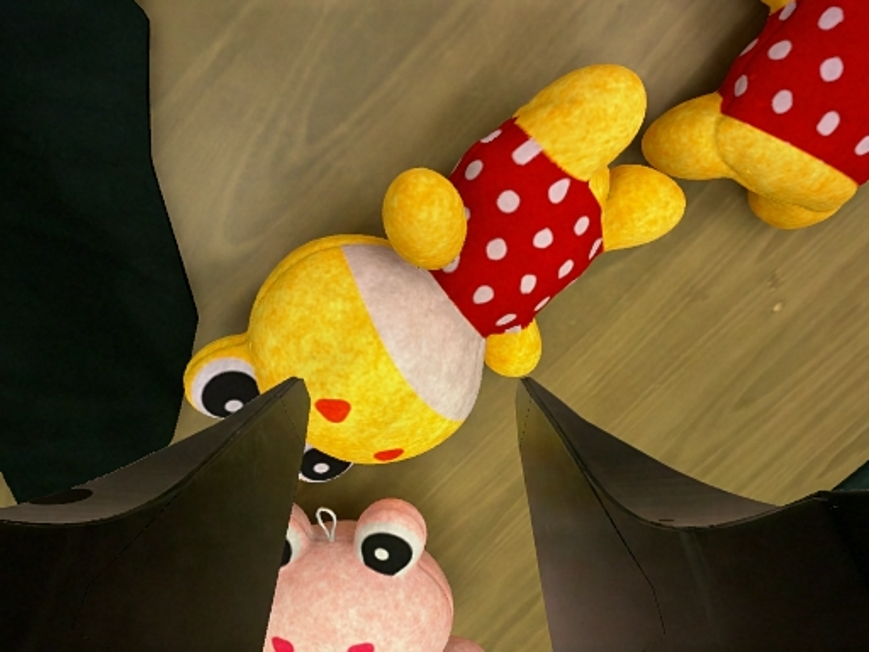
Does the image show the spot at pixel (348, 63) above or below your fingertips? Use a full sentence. The spot at pixel (348, 63) appears above the fingertips in the image.
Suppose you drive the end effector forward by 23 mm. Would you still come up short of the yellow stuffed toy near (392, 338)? Yes.
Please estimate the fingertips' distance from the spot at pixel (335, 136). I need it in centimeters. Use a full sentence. The distance from the fingertips to the spot at pixel (335, 136) is 15.0 cm.
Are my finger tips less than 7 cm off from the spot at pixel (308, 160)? No.
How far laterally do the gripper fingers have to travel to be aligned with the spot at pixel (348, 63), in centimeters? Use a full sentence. The TCP must translate sideways to align with the spot at pixel (348, 63), by 3.0 cm to the left.
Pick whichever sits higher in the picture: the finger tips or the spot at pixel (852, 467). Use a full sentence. The finger tips are higher in the picture.
